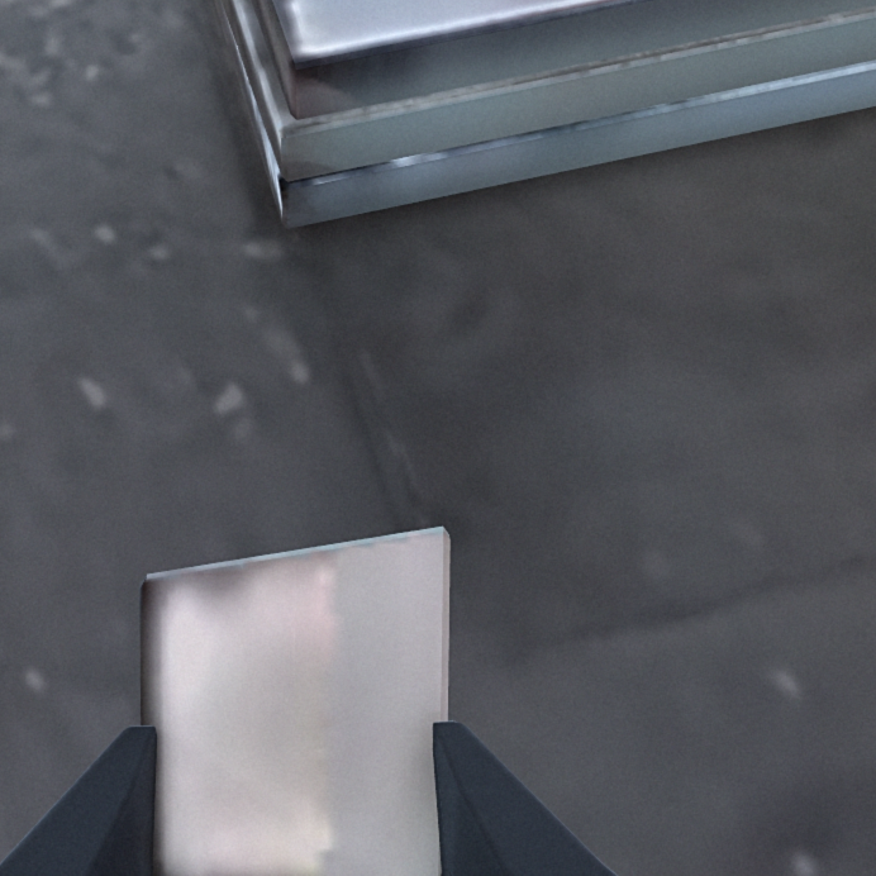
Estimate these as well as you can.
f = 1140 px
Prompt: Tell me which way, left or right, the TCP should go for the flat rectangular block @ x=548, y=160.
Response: right

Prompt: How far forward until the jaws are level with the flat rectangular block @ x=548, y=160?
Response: 0.139 meters

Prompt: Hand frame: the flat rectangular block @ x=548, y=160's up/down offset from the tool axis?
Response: 0.032 meters up

